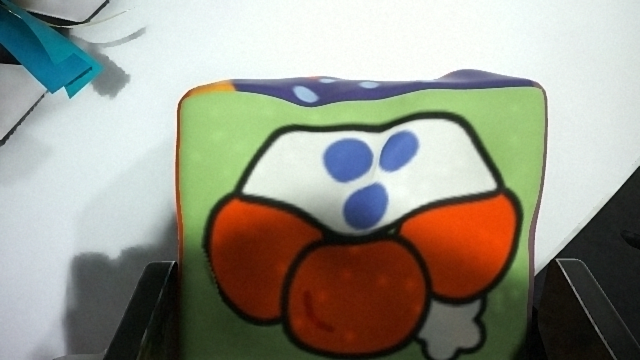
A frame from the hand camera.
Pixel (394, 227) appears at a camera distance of 11 cm.
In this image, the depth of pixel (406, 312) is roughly 11 cm.
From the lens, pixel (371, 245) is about 11 cm away.
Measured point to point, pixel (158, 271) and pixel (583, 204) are 15 cm apart.
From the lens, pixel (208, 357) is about 12 cm away.
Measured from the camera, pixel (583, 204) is 19 cm away.
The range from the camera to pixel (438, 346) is 11 cm.
